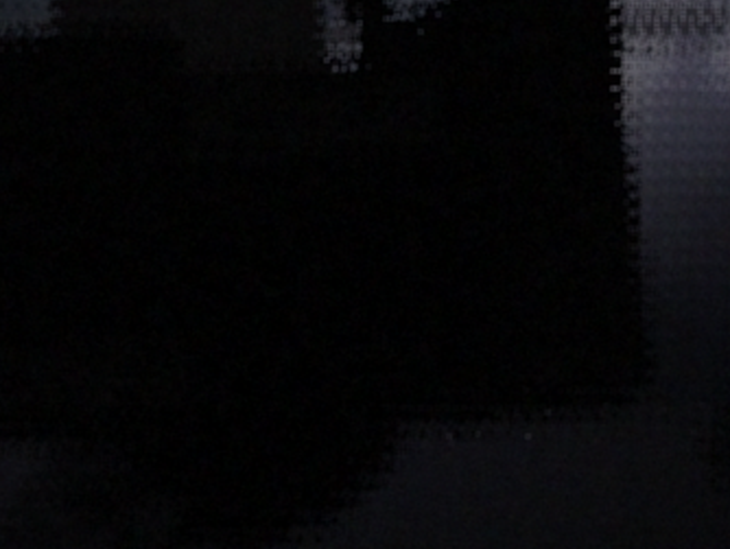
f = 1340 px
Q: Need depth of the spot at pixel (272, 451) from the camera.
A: 9.5 cm
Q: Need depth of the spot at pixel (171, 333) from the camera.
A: 9.7 cm
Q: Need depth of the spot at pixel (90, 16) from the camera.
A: 10.4 cm
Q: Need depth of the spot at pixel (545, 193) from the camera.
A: 10.1 cm
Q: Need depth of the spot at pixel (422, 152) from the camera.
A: 10.2 cm
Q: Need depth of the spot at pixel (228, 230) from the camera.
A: 9.9 cm
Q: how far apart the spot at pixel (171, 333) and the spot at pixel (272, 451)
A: 1.1 cm
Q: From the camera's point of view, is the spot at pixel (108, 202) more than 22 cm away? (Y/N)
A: N
